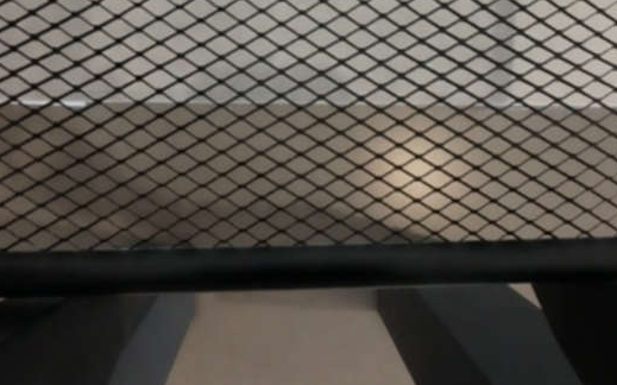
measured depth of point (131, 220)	37 in.
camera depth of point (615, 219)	39 in.
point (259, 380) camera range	39 in.
